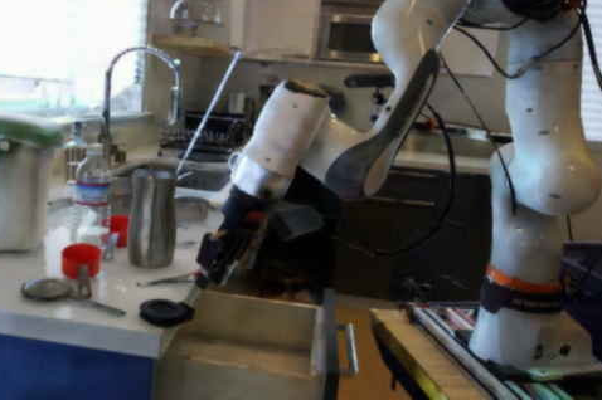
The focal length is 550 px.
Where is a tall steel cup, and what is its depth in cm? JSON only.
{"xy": [159, 233], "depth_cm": 92.1}
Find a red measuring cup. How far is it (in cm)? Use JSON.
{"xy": [85, 261], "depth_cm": 90.7}
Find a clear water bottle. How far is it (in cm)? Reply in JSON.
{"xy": [97, 177], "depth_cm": 94.6}
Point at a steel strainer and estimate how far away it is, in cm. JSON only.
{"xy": [54, 286], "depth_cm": 77.9}
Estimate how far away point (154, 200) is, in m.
0.916
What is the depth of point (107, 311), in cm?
74.6
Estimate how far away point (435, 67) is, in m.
0.813
